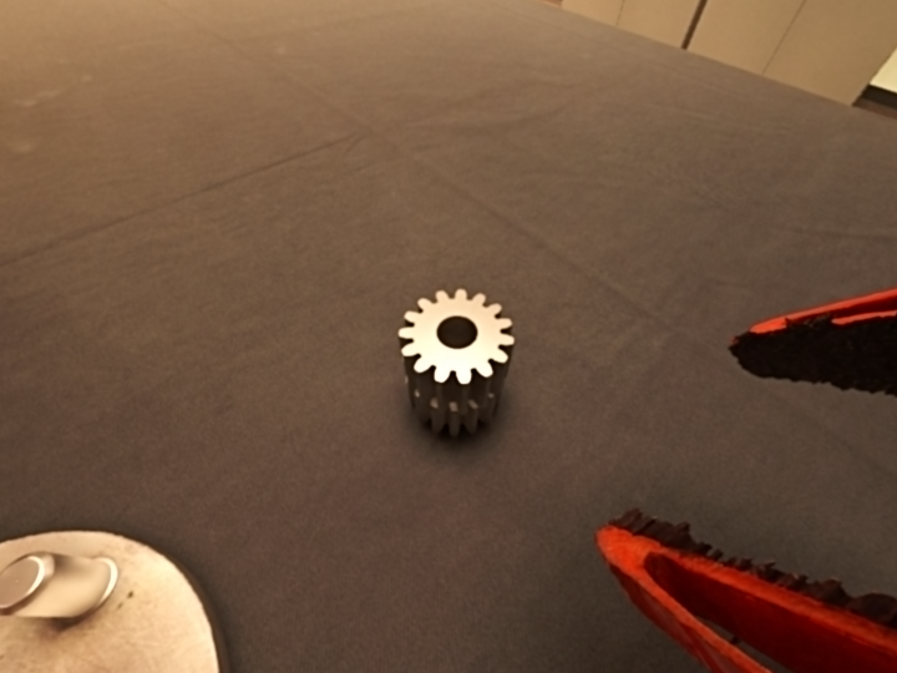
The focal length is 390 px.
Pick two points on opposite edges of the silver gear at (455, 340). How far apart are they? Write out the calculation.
Physical span ≈ 4.4 cm
Opposite edges: (450, 299), (466, 412)
Span in the image = sqrt((466 - 450)^2 + (412 - 299)^2) = 114 px
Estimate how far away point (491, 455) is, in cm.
16.6
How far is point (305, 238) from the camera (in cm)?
24.1
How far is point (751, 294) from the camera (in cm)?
23.7
